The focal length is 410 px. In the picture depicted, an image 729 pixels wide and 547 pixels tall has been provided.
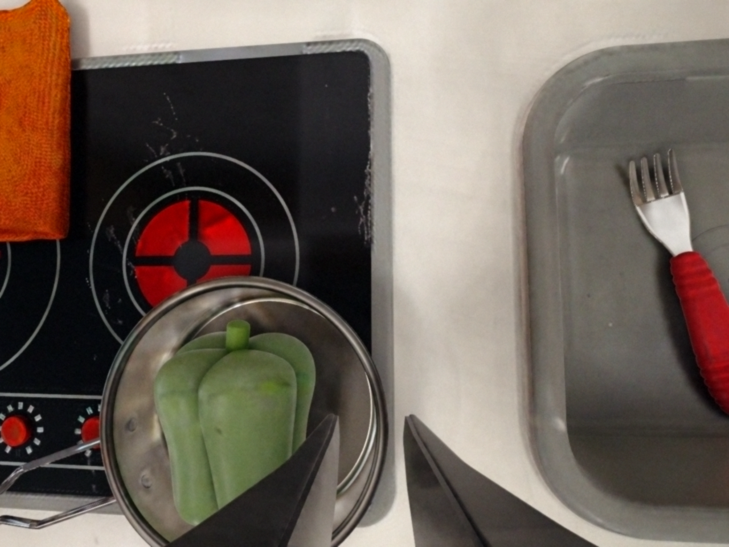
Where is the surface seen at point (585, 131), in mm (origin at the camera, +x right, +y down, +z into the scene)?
(108, -69, 198)

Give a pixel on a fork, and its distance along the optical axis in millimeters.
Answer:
[697, 286], 198 millimeters

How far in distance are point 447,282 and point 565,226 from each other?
0.100 meters

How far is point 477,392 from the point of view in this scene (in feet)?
0.514

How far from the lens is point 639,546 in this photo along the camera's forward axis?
0.147m

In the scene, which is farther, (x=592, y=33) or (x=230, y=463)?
(x=592, y=33)

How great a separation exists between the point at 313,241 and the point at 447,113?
0.076 meters

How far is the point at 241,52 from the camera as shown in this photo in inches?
6.77

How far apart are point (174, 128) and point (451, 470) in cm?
17.1

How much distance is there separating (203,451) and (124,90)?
0.510 ft

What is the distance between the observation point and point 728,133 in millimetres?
200

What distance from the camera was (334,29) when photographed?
0.567 ft

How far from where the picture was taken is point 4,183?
0.171 m

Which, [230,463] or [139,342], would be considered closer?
[230,463]

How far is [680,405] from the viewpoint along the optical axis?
20.7cm

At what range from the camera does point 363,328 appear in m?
0.159

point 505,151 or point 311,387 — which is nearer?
point 311,387

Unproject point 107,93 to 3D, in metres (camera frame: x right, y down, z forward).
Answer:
(-0.112, -0.079, 0.178)
